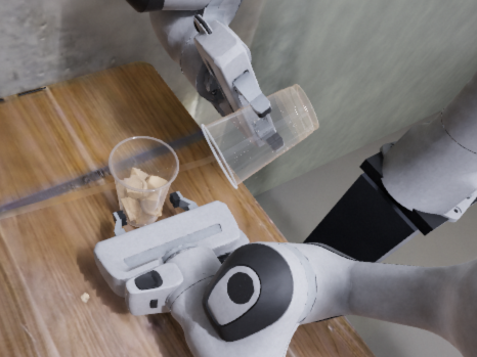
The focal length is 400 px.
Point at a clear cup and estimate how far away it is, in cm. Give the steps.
Position in the image: (244, 136)
Opposite edges: (215, 158), (313, 109)
Size in the image = √((313 - 215)² + (158 - 109)²) = 110 px
True size ≈ 12.5 cm
Distance = focal length · true size / size in the image = 400 · 12.5 / 110 = 45.5 cm
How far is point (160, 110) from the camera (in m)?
0.755
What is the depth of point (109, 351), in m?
0.531
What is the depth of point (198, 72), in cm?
52.7
